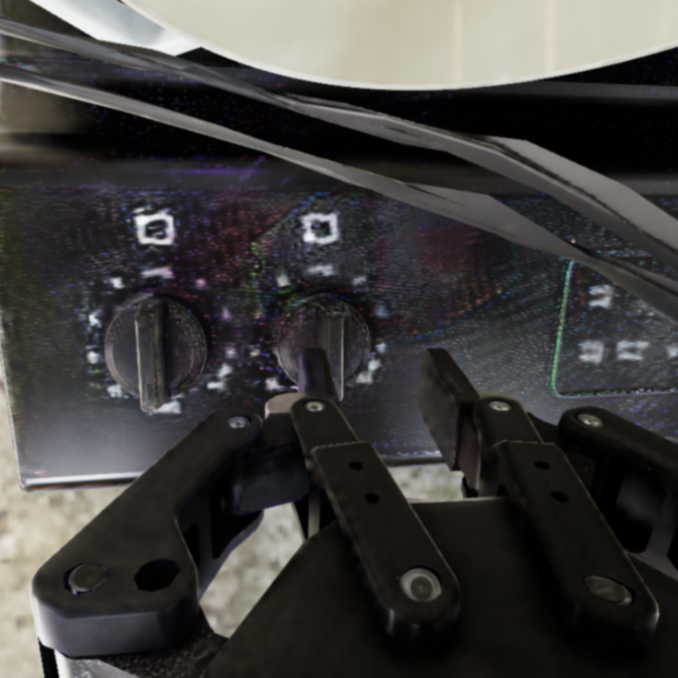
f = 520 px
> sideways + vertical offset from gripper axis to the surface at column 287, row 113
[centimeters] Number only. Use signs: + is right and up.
(-2.3, +8.4)
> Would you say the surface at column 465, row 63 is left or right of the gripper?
right
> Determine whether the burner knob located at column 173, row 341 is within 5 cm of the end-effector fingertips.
no
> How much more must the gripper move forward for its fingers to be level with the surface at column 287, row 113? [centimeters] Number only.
12.2
